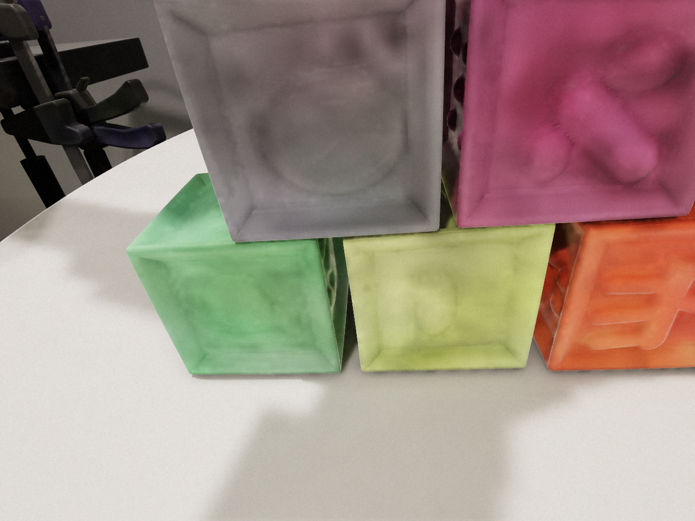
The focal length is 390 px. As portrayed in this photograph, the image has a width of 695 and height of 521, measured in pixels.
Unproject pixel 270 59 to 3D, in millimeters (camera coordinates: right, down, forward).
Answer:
(-16, -41, 80)

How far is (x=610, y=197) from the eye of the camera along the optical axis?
0.302 feet

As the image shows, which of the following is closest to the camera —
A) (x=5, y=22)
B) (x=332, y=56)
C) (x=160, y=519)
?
(x=332, y=56)

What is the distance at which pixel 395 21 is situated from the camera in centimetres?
7.5

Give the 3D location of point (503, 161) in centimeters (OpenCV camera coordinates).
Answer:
(3.6, -2.3, 9.0)

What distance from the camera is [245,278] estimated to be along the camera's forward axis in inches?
4.50

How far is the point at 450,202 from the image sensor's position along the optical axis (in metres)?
0.11

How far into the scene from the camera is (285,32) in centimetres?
7.7

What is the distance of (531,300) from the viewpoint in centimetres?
11.0

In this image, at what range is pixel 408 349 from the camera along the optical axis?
128 mm

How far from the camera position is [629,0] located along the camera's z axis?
0.07 meters

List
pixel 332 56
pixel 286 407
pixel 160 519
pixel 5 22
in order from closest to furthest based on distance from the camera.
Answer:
pixel 332 56 → pixel 160 519 → pixel 286 407 → pixel 5 22

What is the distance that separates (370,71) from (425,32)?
0.042ft

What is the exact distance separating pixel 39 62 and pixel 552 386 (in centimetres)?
52.4

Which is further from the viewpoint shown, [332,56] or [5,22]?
[5,22]

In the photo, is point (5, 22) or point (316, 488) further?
point (5, 22)

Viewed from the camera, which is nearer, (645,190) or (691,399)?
(645,190)

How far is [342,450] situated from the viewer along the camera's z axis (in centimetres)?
11.0

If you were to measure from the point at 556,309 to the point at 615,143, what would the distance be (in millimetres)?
53

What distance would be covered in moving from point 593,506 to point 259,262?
10.3 centimetres

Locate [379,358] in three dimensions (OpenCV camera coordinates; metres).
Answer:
(0.010, 0.032, 0.129)

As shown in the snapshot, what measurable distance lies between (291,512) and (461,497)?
42mm

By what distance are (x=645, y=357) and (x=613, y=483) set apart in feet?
0.14
